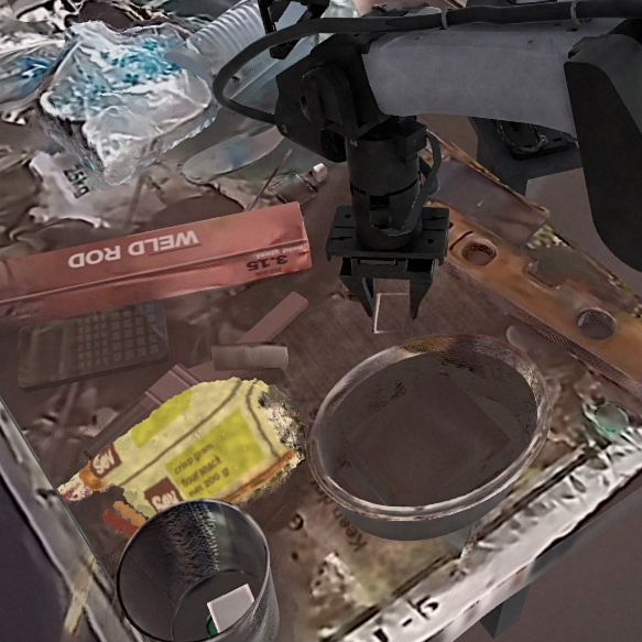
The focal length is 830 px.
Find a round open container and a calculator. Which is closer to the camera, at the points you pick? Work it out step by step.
Round open container: pixel (461, 455), depth ≈ 68.1 cm
Calculator: pixel (50, 362), depth ≈ 81.2 cm
Depths: 68.1 < 81.2
Closer to the camera: round open container
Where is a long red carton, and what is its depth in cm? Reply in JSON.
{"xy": [34, 301], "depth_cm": 82.4}
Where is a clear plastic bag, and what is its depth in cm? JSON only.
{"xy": [120, 124], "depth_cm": 91.6}
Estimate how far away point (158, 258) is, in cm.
84.1
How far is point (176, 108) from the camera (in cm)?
94.8
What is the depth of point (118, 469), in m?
0.70
